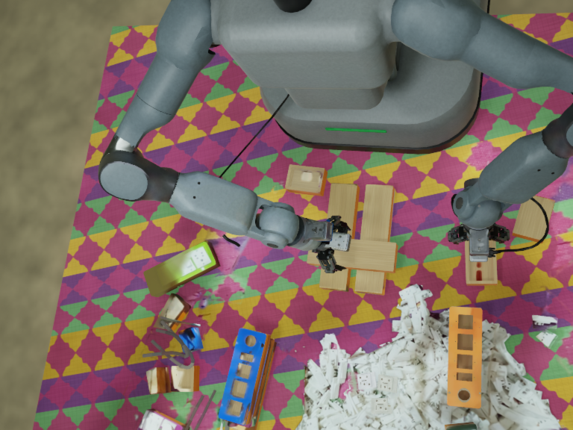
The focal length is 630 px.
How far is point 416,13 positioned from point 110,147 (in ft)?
2.169

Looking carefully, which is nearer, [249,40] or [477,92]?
[249,40]

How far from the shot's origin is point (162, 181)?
130.8 cm

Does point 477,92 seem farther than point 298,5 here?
Yes

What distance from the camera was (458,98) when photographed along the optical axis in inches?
60.39

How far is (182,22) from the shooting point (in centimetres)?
116.2

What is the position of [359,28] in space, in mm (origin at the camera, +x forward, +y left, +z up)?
(1047, -120, 308)

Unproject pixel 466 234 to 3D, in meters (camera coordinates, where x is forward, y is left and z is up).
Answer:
(1.539, -0.438, -0.046)

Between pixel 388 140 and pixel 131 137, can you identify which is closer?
pixel 131 137

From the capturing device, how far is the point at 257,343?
167.8cm

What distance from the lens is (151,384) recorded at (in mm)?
1789

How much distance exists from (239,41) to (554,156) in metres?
0.608

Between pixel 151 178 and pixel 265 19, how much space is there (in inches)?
15.84

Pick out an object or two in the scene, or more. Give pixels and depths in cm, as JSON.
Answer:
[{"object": "long wooden box", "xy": [384, 194], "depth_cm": 175.4}, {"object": "blue slab", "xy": [248, 393], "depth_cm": 165.5}, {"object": "small wooden box", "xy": [318, 175], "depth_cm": 185.8}, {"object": "long orange box", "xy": [474, 402], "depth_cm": 152.6}, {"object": "lime green box", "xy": [207, 261], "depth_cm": 185.8}]

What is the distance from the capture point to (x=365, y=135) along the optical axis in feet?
5.421

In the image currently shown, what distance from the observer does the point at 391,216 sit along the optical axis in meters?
1.755

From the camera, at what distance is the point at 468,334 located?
1598 millimetres

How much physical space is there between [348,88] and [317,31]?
0.196 metres
